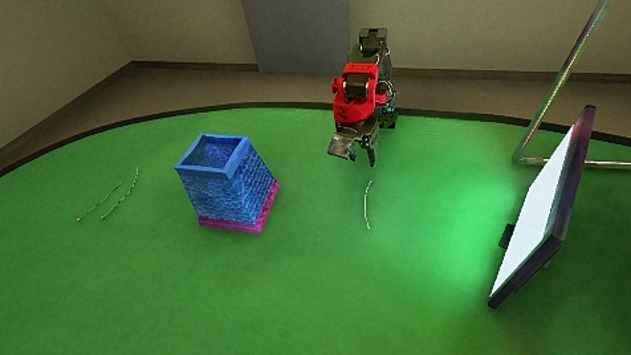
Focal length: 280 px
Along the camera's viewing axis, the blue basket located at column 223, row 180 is 46 cm out.
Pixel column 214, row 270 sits 50 cm from the camera.
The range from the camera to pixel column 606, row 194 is 52 cm.
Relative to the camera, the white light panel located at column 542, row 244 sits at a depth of 28 cm.
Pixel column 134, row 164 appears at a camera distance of 72 cm.
